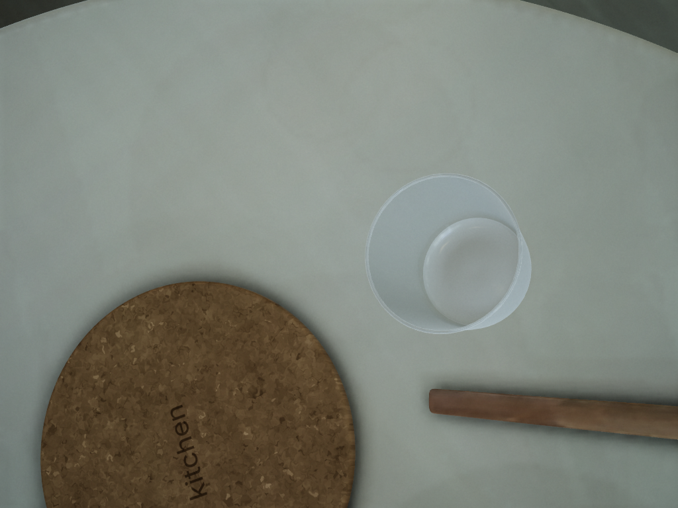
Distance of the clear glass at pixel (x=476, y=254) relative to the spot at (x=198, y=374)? 168mm.
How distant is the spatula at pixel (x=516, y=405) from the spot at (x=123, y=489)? 226mm.
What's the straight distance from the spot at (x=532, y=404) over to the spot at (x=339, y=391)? 103mm.
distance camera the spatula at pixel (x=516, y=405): 646mm.
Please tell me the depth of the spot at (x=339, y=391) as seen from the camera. 677mm.
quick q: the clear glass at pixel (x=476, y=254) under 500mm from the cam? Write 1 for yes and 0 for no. 0
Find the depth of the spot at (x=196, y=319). 711mm.
